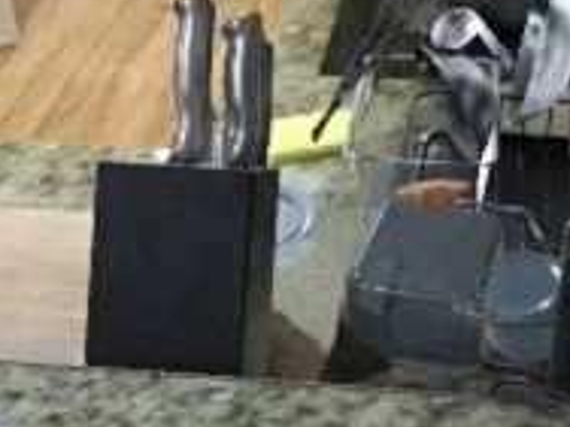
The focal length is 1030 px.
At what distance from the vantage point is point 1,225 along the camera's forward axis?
1088mm

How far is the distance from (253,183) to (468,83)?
0.321m

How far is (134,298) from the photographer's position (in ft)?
2.703

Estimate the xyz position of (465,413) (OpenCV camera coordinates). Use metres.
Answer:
(0.129, 0.143, 0.731)

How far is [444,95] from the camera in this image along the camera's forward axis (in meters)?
1.146

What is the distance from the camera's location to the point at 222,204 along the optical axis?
0.810 metres

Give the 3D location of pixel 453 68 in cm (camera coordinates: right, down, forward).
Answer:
(17.0, -14.7, 102.7)

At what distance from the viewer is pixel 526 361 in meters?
0.910

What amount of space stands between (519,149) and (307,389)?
1.687ft

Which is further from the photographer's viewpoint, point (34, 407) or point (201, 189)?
point (201, 189)

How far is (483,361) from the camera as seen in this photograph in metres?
0.900

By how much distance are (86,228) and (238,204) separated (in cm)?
31.7

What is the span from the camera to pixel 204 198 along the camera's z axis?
2.666 feet

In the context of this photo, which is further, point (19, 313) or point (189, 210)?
point (19, 313)

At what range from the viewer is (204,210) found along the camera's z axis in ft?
2.666

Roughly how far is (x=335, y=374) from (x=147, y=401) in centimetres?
17.5

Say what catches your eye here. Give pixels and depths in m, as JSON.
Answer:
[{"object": "knife block", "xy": [159, 295], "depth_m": 0.820}]
